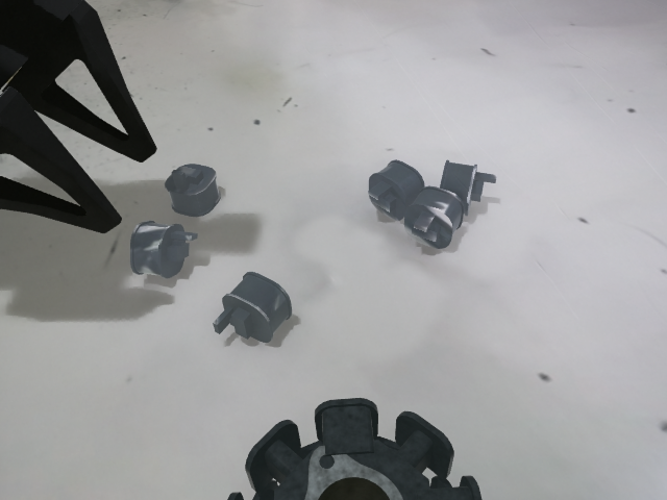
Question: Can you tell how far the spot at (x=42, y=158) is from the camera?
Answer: Around 24.1 centimeters

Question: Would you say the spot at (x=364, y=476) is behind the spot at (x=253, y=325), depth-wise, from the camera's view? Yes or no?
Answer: No

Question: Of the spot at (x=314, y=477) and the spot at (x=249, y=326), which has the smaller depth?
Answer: The spot at (x=314, y=477)

